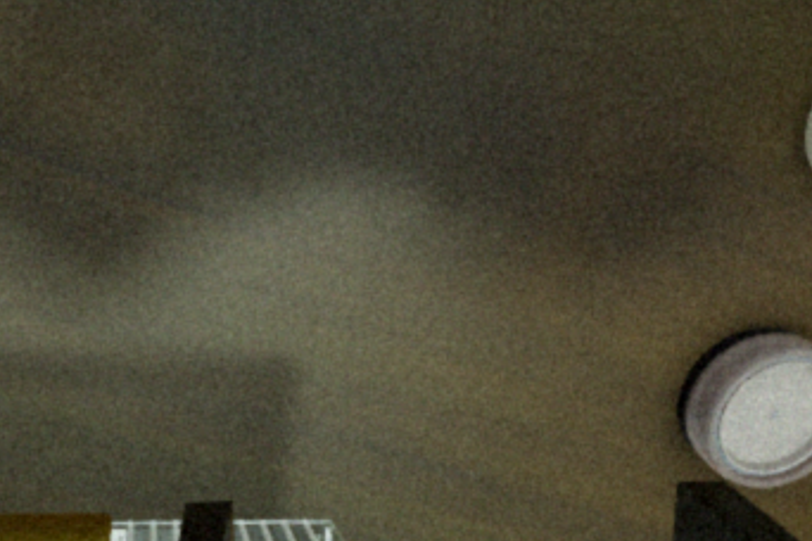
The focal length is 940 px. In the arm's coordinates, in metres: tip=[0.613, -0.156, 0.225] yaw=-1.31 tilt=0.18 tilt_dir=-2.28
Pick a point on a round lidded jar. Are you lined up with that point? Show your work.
Round lidded jar: at (732, 416)
Spot straight below the gripper: (302, 254)
Gap right in the image ≈ 0.159 m
Gap up in the image ≈ -0.069 m
Image right, in the arm's axes = (cos(yaw), sin(yaw)) = (cos(-1.31), sin(-1.31)) = (0.258, -0.966)
Image up, in the arm's axes = (-sin(yaw), cos(yaw)) = (0.966, 0.258)
Move = gap right · image right + gap up · image up = 0.159 · (0.258, -0.966) + (-0.069) · (0.966, 0.258) = (-0.026, -0.171) m
New position = tip + move = (0.613, -0.156) + (-0.026, -0.171) = (0.587, -0.327) m
Length of the move = √((-0.026)² + (-0.171)²) = 0.173 m
Lined up (within 0.02 m)? 0.173 ≥ 0.02, so no
